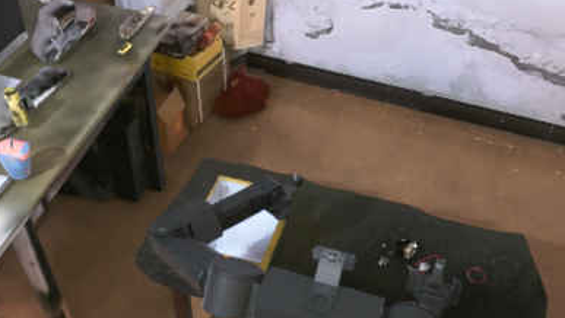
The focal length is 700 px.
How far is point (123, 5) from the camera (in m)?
2.889
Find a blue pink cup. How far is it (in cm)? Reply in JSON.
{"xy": [19, 155], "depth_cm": 189.4}
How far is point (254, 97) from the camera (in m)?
3.476
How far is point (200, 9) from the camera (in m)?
3.350
